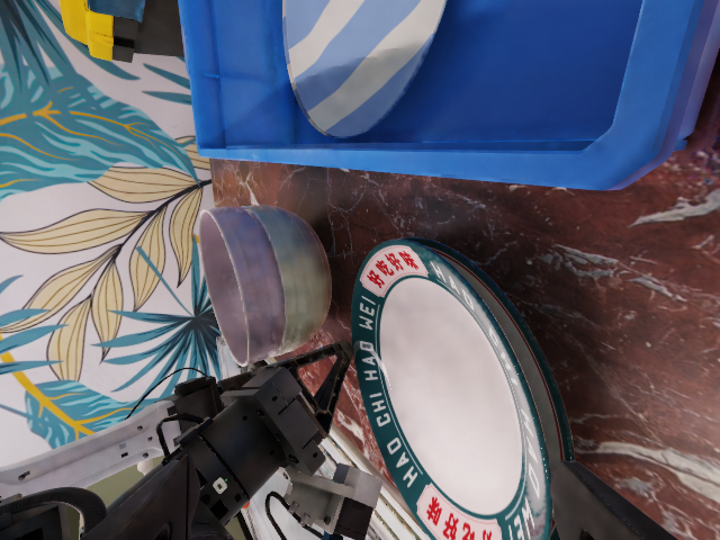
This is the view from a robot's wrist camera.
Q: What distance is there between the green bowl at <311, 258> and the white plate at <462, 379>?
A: The distance is about 168 millimetres.
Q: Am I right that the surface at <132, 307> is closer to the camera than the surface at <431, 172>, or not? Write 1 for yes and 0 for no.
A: 0
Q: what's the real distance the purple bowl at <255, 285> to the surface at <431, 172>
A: approx 208 millimetres
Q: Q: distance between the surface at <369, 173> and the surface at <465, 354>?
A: It comes to 164 millimetres.
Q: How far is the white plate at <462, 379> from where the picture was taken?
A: 208 millimetres from the camera.
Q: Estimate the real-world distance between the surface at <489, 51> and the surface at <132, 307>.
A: About 787 millimetres apart.
